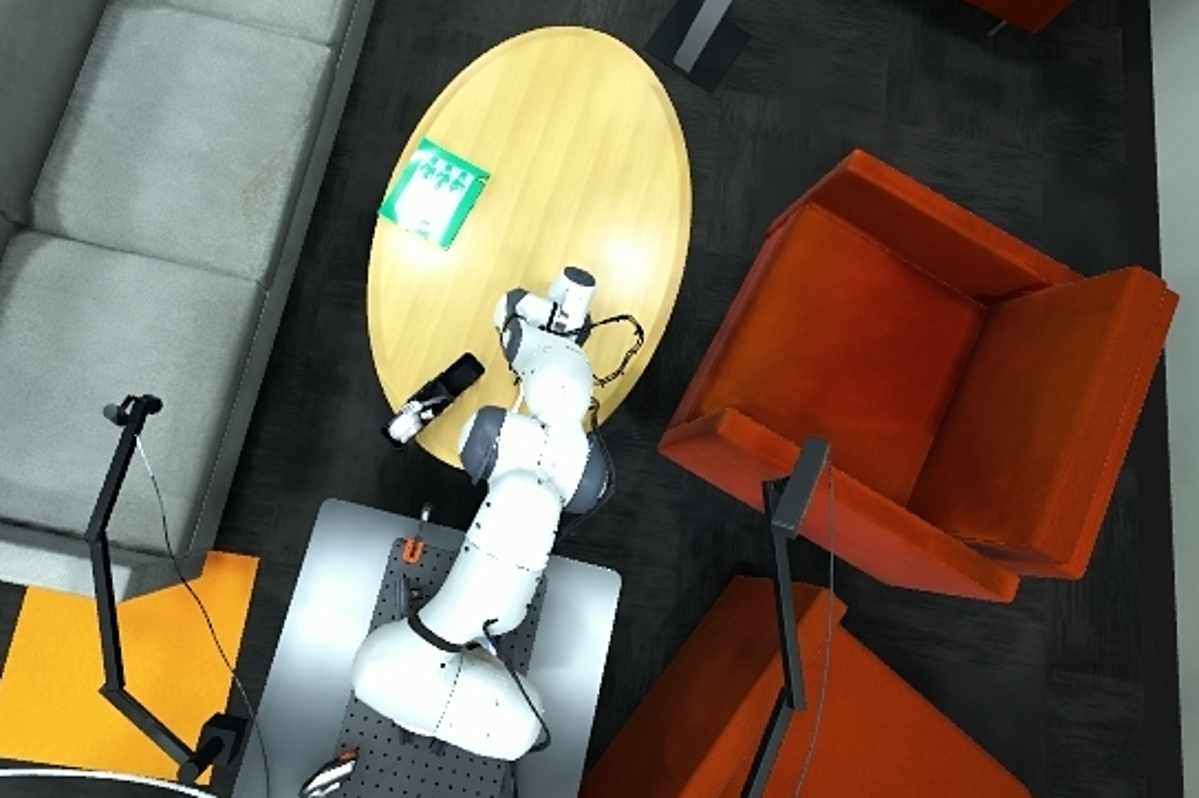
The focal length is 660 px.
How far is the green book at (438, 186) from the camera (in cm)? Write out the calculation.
True size ~ 22.9 cm
Opposite edges: (411, 233), (456, 156)
Size in pixels = sqrt((456 - 411)**2 + (233 - 156)**2) = 89 px
Depth = focal length * true size / size in pixels = 660 * 22.9 / 89 = 169.8 cm
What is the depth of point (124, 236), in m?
1.661
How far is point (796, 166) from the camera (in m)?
2.355
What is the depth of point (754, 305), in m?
1.787
